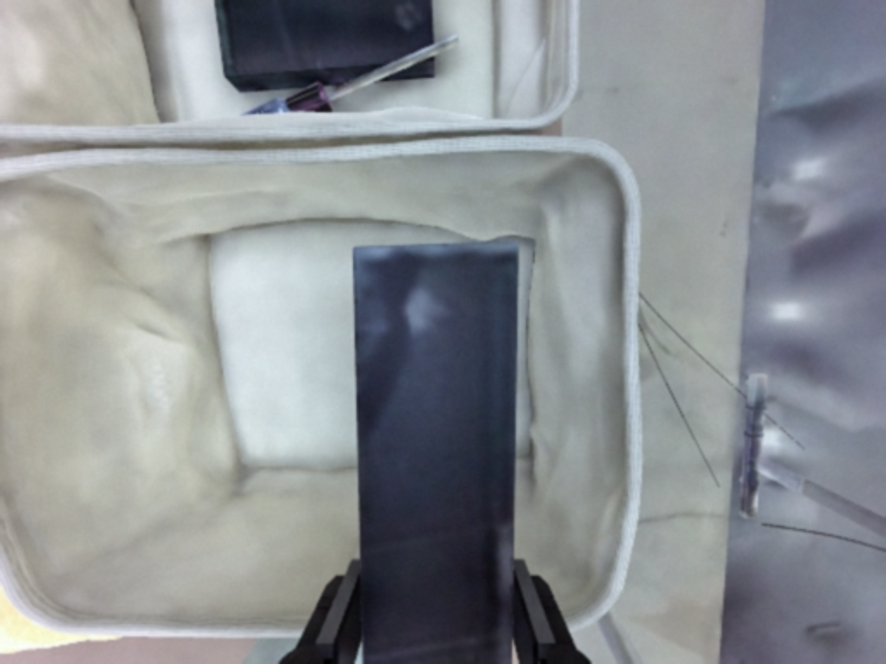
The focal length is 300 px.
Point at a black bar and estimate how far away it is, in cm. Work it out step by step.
Pixel: (455, 388)
Opposite edges: (358, 452), (515, 452)
Size in the image = 515 - 358 = 157 px
True size ~ 5.3 cm
Distance from the camera = focal length * true size / size in the image = 300 * 5.3 / 157 = 10.1 cm
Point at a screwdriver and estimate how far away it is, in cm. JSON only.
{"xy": [300, 104], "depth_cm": 21.7}
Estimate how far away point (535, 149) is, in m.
0.135
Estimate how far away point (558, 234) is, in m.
0.198
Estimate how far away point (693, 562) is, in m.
1.335
